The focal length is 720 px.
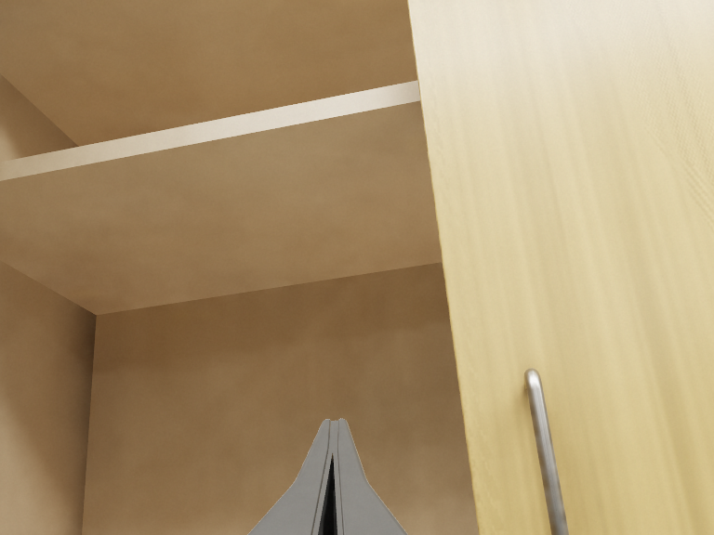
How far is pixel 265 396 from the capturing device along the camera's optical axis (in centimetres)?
78.9

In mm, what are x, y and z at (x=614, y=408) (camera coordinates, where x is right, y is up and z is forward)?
(137, -75, 384)

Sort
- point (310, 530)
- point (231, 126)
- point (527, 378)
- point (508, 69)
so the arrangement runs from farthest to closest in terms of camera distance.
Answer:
point (231, 126)
point (508, 69)
point (527, 378)
point (310, 530)

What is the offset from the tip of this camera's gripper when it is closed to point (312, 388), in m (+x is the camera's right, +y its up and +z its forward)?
(-0.042, -0.088, 0.601)

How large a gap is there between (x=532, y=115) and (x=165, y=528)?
1.868ft

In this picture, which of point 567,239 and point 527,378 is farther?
point 567,239

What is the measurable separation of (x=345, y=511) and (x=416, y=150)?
469 millimetres

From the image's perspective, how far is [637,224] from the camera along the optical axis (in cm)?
41.8

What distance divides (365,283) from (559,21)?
399 mm

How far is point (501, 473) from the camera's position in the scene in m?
0.384

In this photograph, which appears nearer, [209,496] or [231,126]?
[231,126]

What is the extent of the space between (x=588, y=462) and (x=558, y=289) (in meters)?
0.096

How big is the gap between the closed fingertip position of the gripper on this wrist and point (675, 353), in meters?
0.271

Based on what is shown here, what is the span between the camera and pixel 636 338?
394 millimetres

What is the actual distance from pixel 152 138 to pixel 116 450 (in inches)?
15.80

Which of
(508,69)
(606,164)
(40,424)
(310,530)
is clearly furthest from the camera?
(40,424)

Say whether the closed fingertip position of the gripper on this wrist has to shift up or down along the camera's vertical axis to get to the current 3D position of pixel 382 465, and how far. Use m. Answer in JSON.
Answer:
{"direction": "down", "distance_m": 0.158}

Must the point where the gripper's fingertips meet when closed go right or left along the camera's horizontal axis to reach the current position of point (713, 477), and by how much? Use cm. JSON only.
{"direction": "right", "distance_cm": 18.3}

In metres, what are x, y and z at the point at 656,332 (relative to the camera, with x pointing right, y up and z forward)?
(0.163, -0.035, 0.393)

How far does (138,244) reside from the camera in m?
0.705

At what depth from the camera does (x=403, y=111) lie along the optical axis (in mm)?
535

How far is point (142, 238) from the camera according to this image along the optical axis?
0.693 m

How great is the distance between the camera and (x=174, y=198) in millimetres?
627

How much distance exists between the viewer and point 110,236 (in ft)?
2.243

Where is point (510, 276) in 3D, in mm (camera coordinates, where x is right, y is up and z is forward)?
(90, -5, 423)

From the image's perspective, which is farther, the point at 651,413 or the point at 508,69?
the point at 508,69

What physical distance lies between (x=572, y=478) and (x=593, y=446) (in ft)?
0.067
